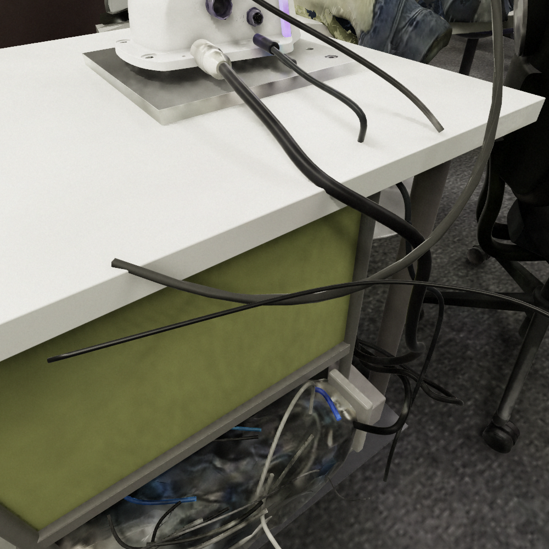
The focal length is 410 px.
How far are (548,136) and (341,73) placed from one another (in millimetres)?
394

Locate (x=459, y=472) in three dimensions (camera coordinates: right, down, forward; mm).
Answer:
(394, 423, 865)

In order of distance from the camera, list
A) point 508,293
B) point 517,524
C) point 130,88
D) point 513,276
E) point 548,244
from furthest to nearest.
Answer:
point 513,276
point 508,293
point 517,524
point 548,244
point 130,88

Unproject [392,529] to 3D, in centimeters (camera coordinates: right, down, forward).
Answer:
(23.0, 49.8, 79.1)

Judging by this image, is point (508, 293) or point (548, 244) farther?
point (508, 293)

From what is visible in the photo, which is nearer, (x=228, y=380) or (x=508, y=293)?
(x=228, y=380)

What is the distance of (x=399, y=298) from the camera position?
2.143ft

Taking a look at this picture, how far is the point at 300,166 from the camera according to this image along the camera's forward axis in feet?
0.949

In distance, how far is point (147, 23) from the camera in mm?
412

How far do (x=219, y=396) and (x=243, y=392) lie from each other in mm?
36

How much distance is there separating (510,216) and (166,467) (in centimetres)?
87.6

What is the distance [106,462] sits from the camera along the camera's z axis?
0.405 metres

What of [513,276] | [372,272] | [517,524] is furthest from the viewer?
[372,272]

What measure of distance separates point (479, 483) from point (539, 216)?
0.561m

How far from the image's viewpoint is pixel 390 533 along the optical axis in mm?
787

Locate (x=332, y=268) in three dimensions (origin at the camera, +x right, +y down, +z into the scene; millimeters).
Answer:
(65, -6, 448)

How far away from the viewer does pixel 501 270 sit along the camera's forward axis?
1.318 metres

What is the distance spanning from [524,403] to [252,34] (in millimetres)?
1003

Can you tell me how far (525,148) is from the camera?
700 millimetres

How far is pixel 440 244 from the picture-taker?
1.425 meters

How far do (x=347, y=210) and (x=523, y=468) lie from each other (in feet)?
2.655

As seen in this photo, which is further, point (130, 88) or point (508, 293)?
point (508, 293)

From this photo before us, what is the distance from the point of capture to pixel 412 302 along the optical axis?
34.7 centimetres
